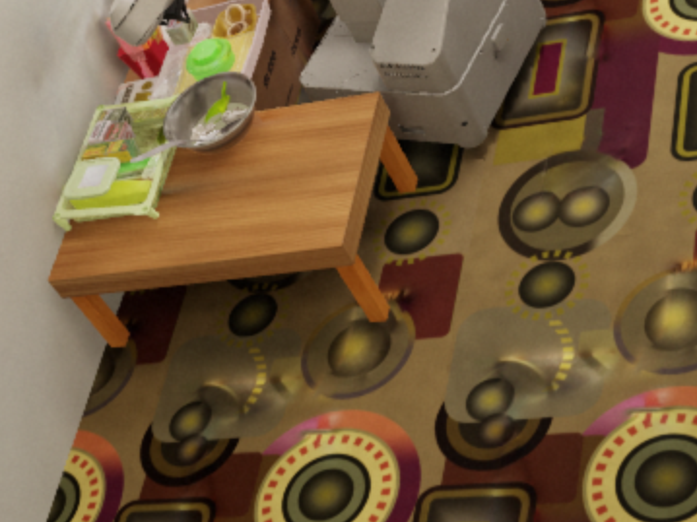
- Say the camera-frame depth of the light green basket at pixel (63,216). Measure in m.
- 4.32 metres
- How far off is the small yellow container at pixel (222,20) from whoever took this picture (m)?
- 4.68 metres
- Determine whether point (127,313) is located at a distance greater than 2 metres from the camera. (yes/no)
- yes
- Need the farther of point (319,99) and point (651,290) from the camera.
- point (319,99)
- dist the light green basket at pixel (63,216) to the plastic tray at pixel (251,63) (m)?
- 0.66 metres
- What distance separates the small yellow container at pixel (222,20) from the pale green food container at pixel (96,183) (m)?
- 0.65 metres
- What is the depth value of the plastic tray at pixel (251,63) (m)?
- 4.49 metres
